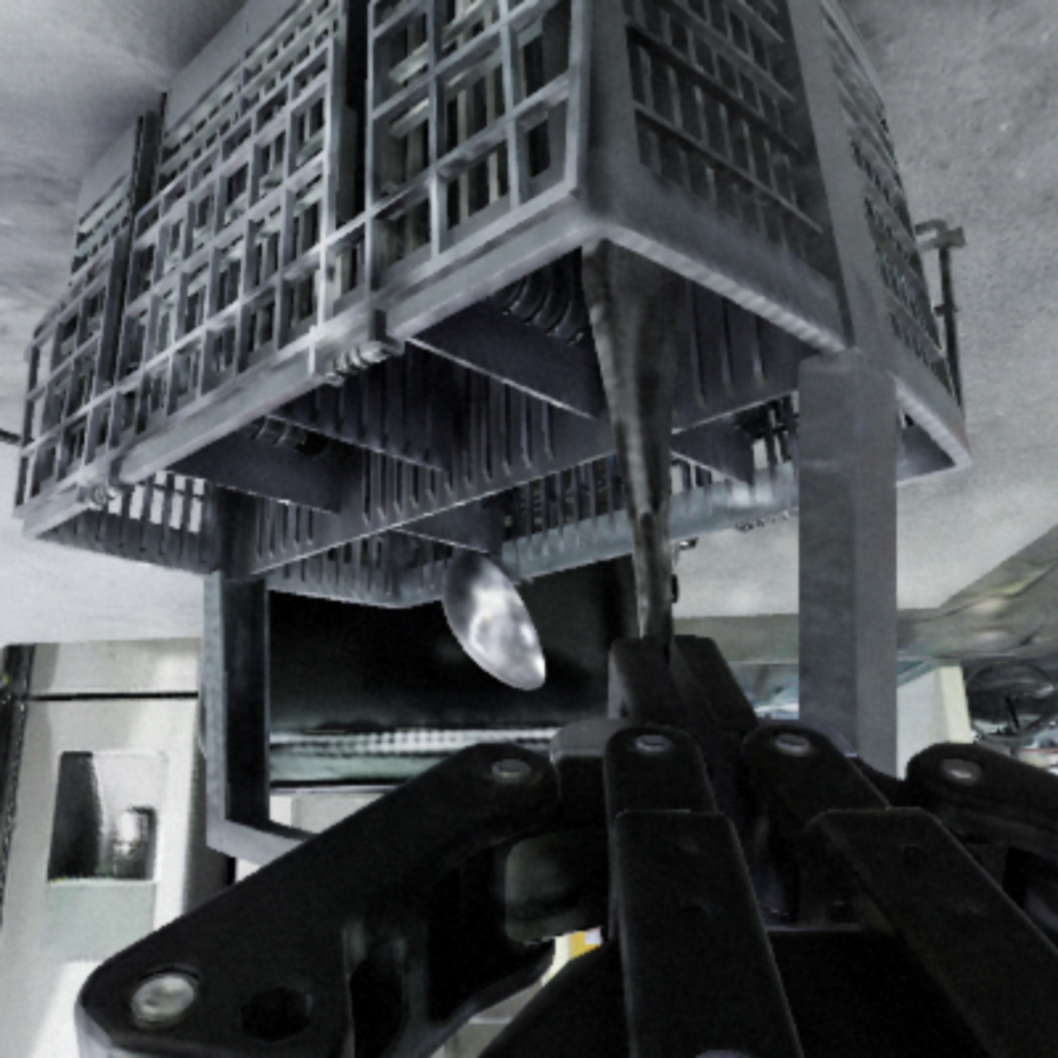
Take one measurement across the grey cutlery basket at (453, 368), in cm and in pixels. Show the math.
Actual size ~ 24.5 cm
Edges: (21, 433), (967, 433)
Size in pixels = 967 - 21 = 946 px
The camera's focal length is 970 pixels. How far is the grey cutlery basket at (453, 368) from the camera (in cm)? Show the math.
Depth = focal length * actual size / size in pixels = 970 * 24.5 / 946 = 25.1 cm
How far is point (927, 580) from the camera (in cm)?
86.3
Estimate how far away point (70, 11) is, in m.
0.25
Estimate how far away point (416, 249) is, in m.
0.17
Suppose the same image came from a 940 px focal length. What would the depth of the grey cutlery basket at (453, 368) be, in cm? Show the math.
Depth = focal length * actual size / size in pixels = 940 * 24.5 / 946 = 24.3 cm
